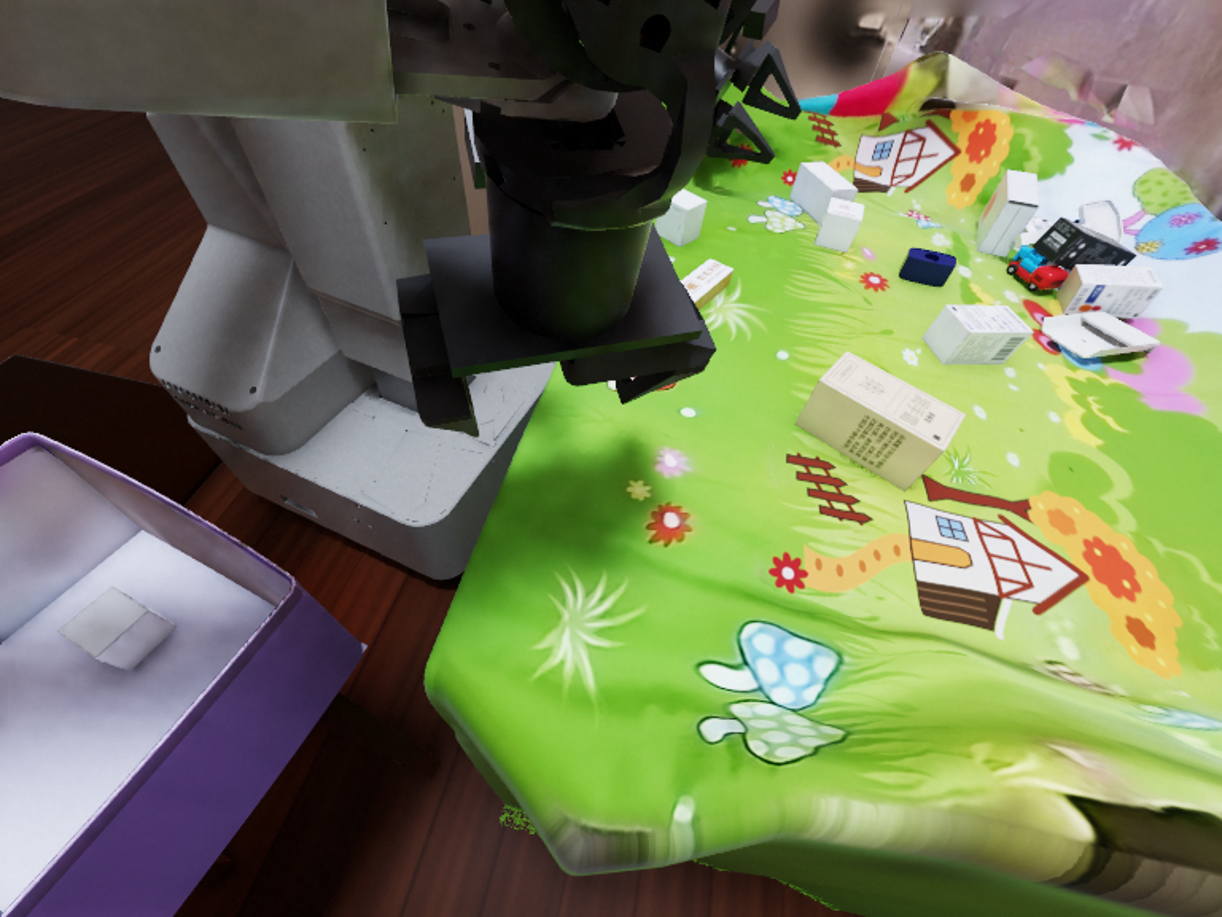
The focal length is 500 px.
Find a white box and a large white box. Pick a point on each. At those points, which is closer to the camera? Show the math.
White box: pixel (982, 346), depth ≈ 45.6 cm
Large white box: pixel (1009, 202), depth ≈ 56.6 cm
Comparison: 45.6 < 56.6
Answer: white box
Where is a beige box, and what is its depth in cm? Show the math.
Location: (847, 416)
Edge pixels: (855, 461), (902, 380)
Size in the image = √((902 - 855)² + (461 - 380)²) = 94 px
True size ≈ 7.0 cm
Distance from the camera = focal length × true size / size in the image = 500 × 7.0 / 94 = 37.2 cm
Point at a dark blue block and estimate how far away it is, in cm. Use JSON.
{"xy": [910, 271], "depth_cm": 55.8}
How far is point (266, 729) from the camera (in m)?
0.30
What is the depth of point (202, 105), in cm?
9.3
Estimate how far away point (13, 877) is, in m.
0.29
